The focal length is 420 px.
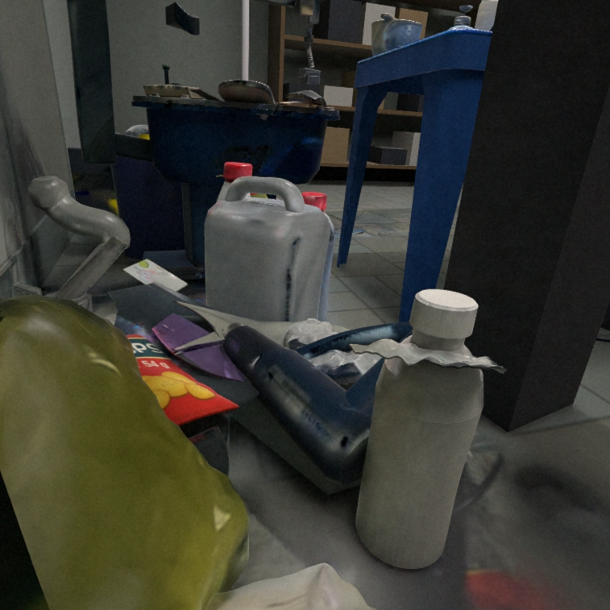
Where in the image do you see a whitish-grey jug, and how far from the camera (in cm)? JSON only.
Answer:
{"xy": [246, 246], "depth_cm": 60.1}

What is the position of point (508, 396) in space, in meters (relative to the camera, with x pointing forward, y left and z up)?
(0.506, -0.248, -0.112)

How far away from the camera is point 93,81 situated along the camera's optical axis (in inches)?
29.09

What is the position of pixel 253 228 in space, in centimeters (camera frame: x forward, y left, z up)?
(58.7, 7.3, 10.8)

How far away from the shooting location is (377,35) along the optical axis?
0.871 meters

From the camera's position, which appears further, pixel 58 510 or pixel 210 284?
pixel 210 284

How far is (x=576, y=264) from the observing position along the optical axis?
0.451 m

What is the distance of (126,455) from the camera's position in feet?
0.885

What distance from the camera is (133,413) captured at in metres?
0.292

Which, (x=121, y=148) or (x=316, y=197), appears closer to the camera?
(x=316, y=197)

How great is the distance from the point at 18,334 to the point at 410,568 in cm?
34.4

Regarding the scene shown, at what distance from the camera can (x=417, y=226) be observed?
0.733 m

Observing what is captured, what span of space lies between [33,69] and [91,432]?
1.130m

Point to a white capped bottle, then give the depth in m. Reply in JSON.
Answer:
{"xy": [404, 440], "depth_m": 0.307}

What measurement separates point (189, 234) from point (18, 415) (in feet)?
2.383

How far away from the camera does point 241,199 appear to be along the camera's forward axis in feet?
2.116

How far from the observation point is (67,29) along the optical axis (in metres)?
1.526

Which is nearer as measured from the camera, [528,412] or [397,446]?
[397,446]

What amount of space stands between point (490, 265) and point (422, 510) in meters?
0.305
